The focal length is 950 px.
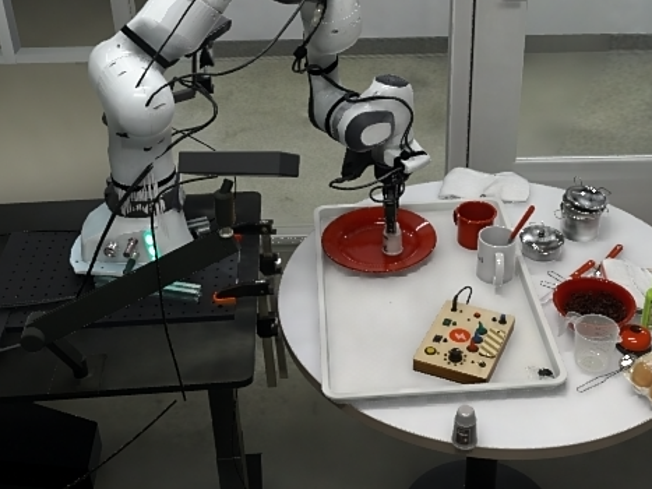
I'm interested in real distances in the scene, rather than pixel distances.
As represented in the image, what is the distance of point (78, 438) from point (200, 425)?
331 millimetres

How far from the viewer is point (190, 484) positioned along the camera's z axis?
8.405 feet

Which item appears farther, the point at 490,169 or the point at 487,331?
the point at 490,169

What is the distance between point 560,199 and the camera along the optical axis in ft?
7.457

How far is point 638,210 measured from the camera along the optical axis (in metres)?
3.327

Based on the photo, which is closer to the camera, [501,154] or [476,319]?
[476,319]

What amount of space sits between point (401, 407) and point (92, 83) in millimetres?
782

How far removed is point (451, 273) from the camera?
2033mm

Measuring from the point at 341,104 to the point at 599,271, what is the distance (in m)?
0.675

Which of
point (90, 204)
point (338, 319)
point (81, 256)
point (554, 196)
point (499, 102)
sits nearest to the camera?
point (81, 256)

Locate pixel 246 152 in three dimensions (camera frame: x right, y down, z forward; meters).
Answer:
(-0.100, -0.116, 1.202)

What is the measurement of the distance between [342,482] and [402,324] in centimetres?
79.8

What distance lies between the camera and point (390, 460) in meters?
2.592

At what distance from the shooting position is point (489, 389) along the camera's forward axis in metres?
1.704

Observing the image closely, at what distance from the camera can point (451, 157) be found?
10.507 ft

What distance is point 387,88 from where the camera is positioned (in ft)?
6.048

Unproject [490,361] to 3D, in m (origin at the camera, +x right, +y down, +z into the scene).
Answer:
(0.306, 0.216, 1.754)
